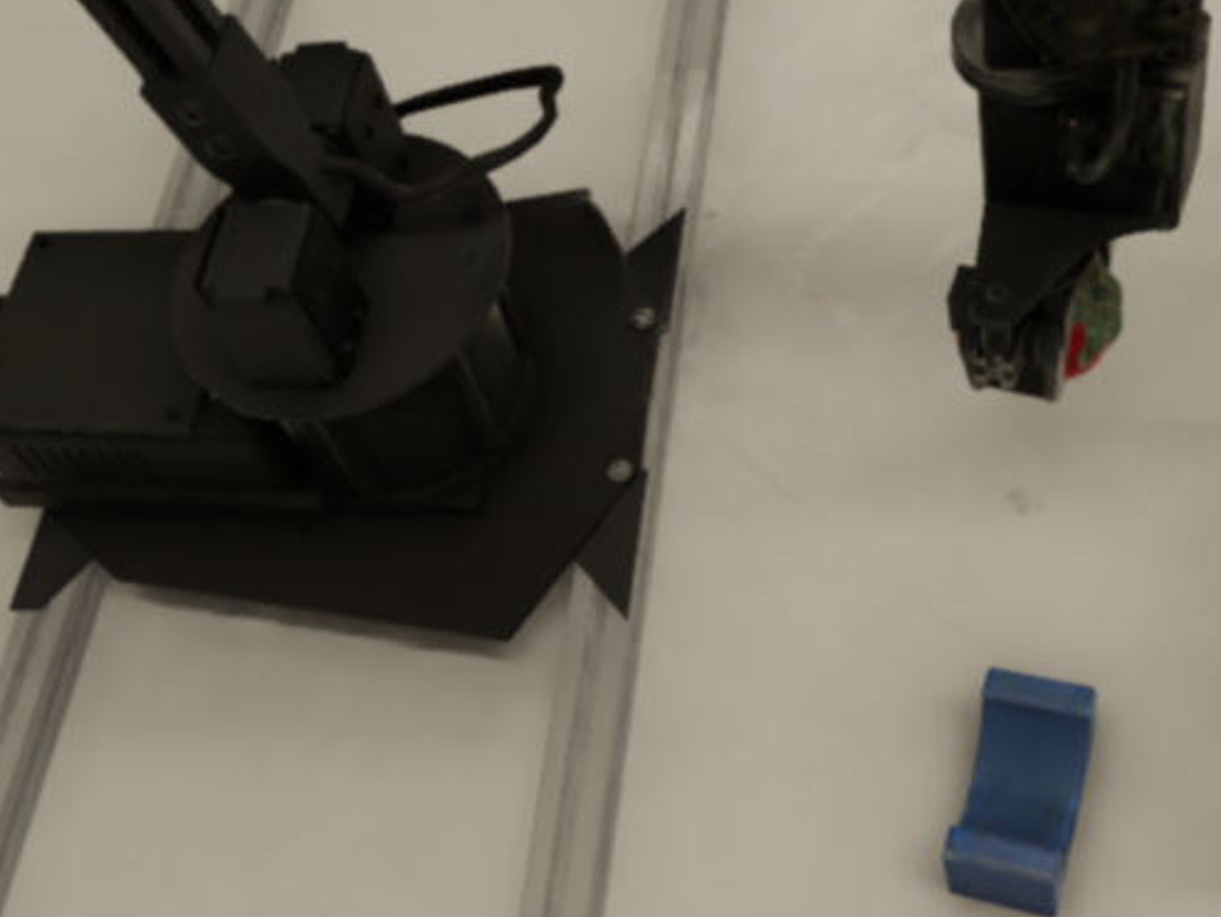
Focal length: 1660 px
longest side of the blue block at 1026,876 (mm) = 64
